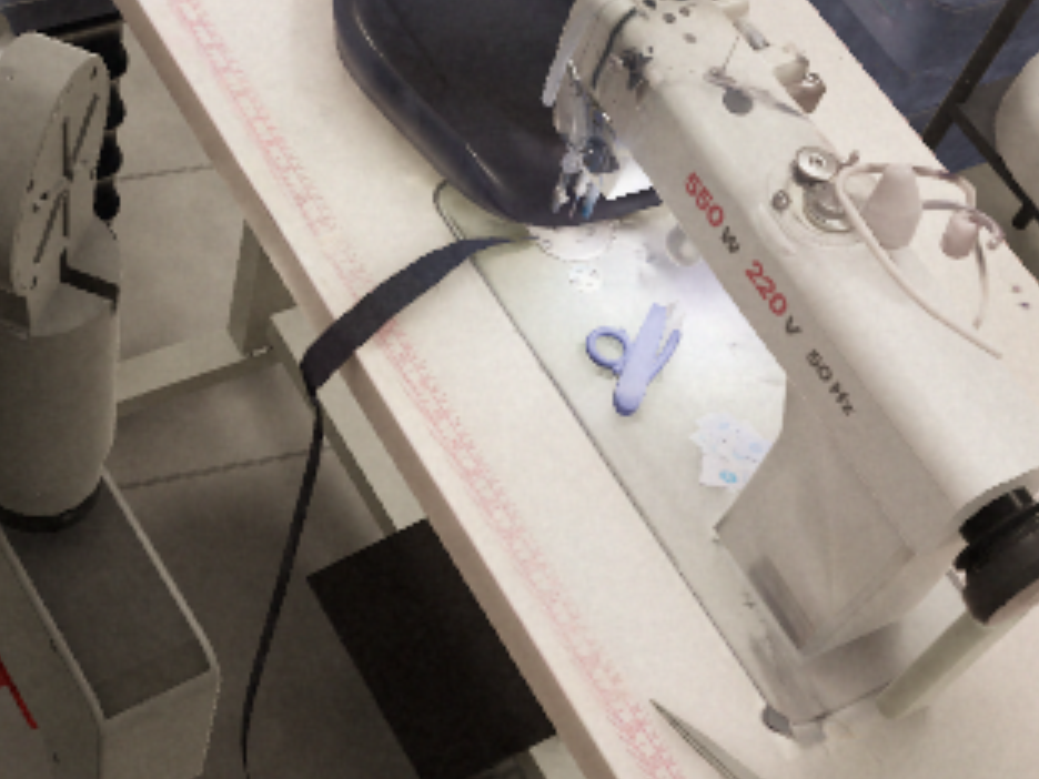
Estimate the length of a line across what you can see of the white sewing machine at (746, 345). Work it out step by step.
Actual size ≈ 28.9 cm
Edges: (593, 444), (975, 199)
Size in the image = √((975 - 593)² + (444 - 199)²) = 454 px
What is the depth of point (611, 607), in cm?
111.3
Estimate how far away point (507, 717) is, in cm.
178.3
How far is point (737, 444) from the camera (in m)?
1.186
